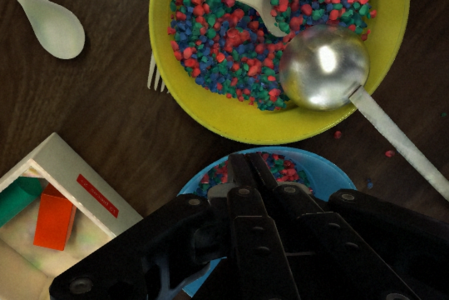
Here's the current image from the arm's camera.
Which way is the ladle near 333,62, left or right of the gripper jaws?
right
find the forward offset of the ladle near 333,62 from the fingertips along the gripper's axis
approximately 8.7 cm
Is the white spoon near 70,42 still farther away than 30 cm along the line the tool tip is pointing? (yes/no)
no
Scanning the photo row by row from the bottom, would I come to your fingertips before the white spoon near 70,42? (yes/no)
yes
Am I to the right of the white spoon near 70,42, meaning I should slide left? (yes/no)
yes
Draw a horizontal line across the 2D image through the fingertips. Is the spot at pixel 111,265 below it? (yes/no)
yes
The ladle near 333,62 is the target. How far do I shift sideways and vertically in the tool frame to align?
7.6 cm to the right, 3.9 cm up
